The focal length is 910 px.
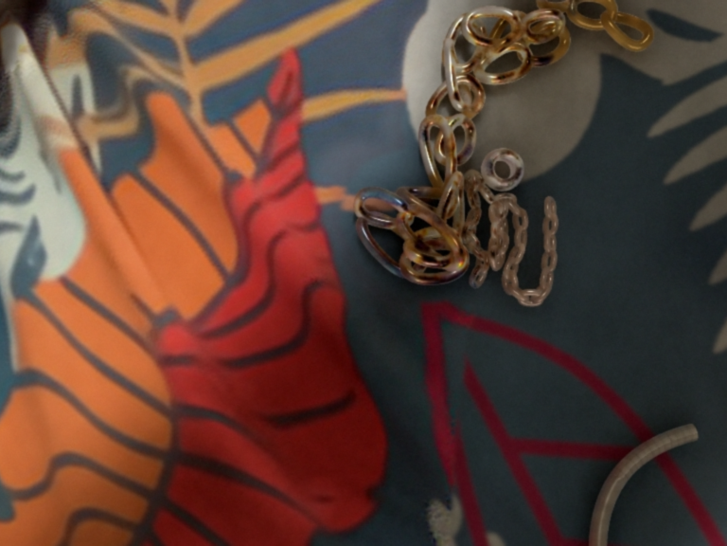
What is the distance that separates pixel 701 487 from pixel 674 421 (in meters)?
0.012

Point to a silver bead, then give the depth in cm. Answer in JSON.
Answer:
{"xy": [507, 154], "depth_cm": 18.0}

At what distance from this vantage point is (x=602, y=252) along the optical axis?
7.05 inches

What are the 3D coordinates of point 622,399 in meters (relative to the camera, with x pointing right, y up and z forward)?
(0.048, -0.023, 0.169)

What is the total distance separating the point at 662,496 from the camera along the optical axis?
16.2 cm

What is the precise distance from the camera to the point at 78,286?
0.175 m

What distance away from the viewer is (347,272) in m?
0.179

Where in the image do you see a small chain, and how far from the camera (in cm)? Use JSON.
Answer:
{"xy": [473, 245], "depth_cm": 17.7}

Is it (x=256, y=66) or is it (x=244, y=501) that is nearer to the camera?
(x=244, y=501)

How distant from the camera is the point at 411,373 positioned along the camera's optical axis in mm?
172

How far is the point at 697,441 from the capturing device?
0.542 ft

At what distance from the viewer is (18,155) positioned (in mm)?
184

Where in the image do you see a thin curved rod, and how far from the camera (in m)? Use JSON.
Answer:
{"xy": [612, 480], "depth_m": 0.161}

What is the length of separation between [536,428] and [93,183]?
0.097 metres

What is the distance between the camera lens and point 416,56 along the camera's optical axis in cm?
19.7

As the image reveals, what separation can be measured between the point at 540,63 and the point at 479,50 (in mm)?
13

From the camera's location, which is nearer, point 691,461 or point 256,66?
point 691,461

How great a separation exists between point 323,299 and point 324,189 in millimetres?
24

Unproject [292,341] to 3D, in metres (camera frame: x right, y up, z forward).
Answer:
(-0.013, -0.013, 0.172)
